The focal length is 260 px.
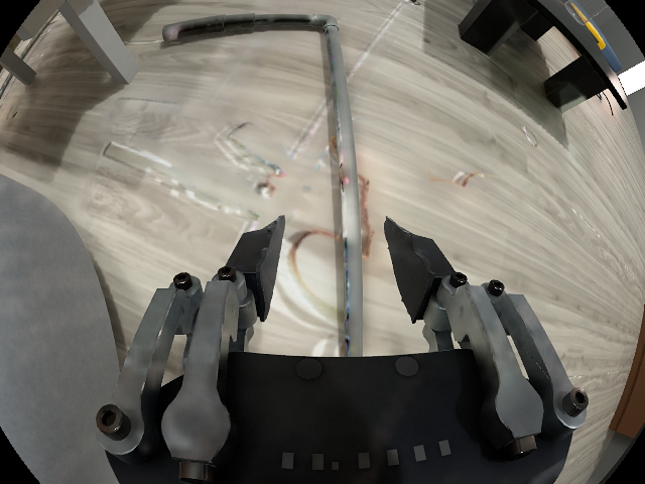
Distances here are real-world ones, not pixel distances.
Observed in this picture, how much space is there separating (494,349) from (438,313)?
32 mm

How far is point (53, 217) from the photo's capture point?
183 mm

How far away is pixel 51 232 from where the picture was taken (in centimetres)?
16.4

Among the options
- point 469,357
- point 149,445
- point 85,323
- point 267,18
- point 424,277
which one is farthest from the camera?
point 267,18

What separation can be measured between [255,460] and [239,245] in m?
0.071

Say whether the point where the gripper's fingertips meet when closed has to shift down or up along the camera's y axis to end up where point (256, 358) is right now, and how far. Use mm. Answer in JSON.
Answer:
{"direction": "down", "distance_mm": 35}

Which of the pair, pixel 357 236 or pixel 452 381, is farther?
pixel 357 236

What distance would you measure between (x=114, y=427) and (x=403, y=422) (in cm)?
4.5

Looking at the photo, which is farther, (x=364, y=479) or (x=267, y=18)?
(x=267, y=18)

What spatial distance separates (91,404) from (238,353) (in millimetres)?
278

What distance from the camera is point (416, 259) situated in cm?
8.5

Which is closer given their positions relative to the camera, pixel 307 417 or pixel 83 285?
pixel 307 417

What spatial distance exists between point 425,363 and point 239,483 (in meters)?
0.041

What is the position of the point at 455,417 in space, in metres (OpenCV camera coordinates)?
(0.024, 0.031, 0.034)

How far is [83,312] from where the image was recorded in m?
0.174

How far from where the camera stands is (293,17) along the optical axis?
0.326m

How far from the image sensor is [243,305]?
2.71 inches

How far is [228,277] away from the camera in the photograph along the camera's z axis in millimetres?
66

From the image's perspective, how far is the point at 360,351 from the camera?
0.300 metres

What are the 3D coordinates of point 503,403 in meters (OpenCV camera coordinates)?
(0.030, 0.027, 0.029)

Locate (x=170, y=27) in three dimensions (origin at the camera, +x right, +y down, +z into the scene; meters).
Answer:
(-0.270, -0.381, 0.283)

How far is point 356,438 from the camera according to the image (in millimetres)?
32

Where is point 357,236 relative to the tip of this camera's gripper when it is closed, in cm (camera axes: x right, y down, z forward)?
(3.5, 0.5, 17.3)

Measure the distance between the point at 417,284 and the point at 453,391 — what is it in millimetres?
46

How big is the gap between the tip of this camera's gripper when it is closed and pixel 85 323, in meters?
0.269

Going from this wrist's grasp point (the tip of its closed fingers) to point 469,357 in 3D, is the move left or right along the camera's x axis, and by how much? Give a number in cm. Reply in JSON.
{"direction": "right", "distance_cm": 2.6}

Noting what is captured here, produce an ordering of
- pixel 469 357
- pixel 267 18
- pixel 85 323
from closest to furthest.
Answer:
pixel 469 357, pixel 85 323, pixel 267 18
